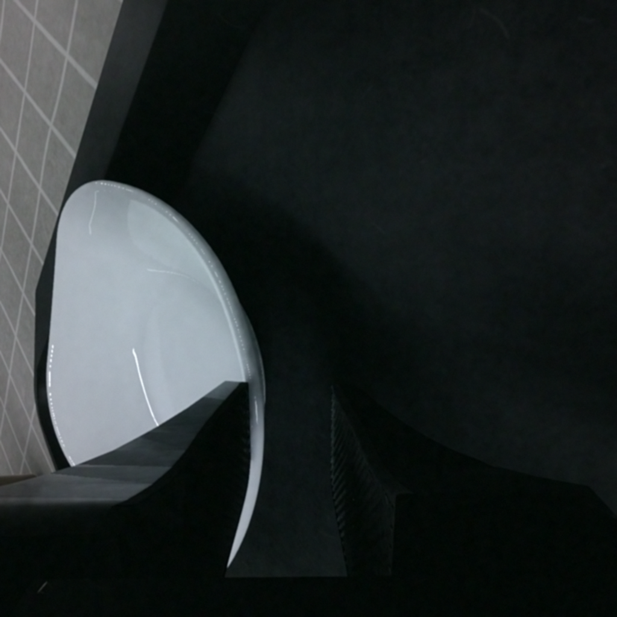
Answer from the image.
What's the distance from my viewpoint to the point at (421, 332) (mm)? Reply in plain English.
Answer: I'd say 117 millimetres.
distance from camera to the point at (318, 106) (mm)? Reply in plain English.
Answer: About 131 millimetres from the camera.
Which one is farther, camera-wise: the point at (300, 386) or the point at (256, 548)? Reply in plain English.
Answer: The point at (256, 548) sits farther back.
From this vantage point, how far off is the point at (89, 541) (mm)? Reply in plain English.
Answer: Maybe 42 millimetres.
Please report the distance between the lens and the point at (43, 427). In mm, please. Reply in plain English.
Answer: Maybe 253 millimetres.
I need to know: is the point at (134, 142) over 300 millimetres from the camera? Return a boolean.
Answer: false
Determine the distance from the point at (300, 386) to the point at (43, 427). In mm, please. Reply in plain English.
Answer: Somewhere around 176 millimetres.
